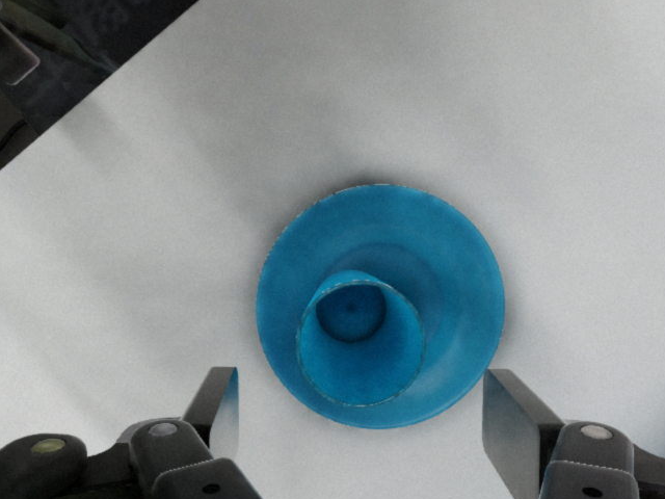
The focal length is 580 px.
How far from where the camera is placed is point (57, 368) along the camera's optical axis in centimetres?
24.1

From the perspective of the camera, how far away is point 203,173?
0.23m

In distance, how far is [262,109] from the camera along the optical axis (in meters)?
0.23

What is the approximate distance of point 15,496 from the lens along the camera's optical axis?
3.32 inches

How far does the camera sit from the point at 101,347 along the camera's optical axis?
0.24 m

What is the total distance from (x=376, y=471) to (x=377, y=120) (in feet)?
0.48

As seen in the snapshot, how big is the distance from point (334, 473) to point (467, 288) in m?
0.10

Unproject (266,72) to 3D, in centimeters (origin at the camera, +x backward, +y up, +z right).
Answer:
(-22.7, 7.1, -2.7)

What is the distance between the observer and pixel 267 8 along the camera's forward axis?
0.22 meters

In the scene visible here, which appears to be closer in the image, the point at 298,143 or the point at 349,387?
the point at 349,387

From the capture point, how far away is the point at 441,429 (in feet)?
0.82

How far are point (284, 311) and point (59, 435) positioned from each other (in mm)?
137

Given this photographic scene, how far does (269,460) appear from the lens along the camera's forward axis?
249 mm

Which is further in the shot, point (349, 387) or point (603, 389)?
point (603, 389)

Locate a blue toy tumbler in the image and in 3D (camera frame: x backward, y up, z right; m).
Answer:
[353, 337], at (-0.236, -0.035, 0.008)

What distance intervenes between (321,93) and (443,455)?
160mm

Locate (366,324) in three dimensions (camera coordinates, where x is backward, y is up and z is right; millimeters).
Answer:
(-235, -30, 13)
